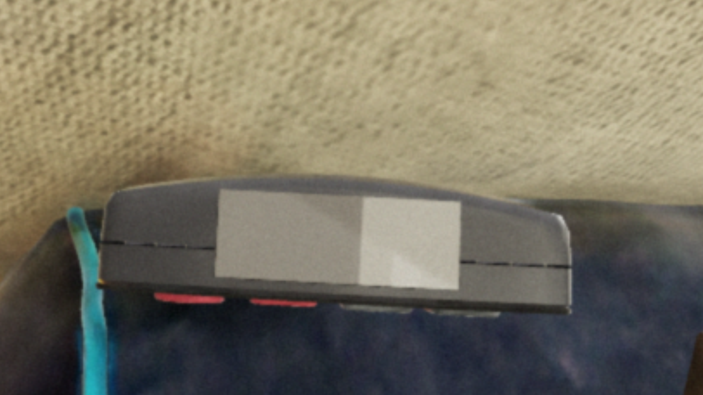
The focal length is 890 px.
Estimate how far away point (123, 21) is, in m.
0.170
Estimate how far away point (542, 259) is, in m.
0.089
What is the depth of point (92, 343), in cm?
17.6
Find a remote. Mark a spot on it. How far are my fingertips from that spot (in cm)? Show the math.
Where the fingertips would meet: pixel (293, 345), depth ≈ 11.2 cm
Remote: pixel (191, 227), depth ≈ 8.9 cm
Ahead = object depth − fingertip depth = 8.9 − 11.2 = -2.3 cm
Right of the fingertips ≈ -1.2 cm
Down from the fingertips ≈ -1.8 cm
Straight-line distance = √(ahead² + right² + down²) = √((-2.3)² + (-1.2)² + (-1.8)²) = 3.2 cm
